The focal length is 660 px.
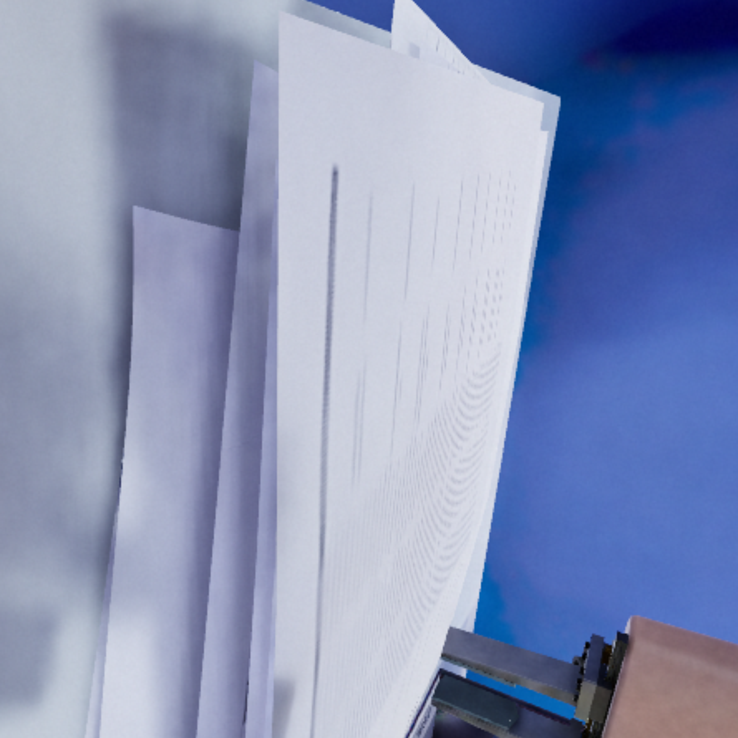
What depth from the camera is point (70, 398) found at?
12.8 cm

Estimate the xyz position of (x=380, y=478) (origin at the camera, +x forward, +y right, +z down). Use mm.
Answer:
(159, 1, 27)

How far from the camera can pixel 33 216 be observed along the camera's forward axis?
0.371ft

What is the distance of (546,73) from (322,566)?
0.60 meters

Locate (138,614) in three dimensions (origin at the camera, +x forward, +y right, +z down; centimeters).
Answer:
(15.5, -6.0, 6.3)

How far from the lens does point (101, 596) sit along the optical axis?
0.15m

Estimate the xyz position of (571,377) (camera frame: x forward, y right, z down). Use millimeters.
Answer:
(692, 184, 12)

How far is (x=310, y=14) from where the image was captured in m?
0.20

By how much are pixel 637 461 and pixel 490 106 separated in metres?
0.56

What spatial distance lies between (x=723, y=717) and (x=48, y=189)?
1.144 feet

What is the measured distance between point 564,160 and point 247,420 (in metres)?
0.55

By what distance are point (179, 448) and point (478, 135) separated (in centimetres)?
11.7

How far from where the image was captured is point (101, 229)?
130mm

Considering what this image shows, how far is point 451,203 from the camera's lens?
178 millimetres

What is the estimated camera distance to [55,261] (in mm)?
119

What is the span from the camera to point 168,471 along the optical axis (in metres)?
0.16

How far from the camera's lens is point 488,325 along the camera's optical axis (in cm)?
25.3
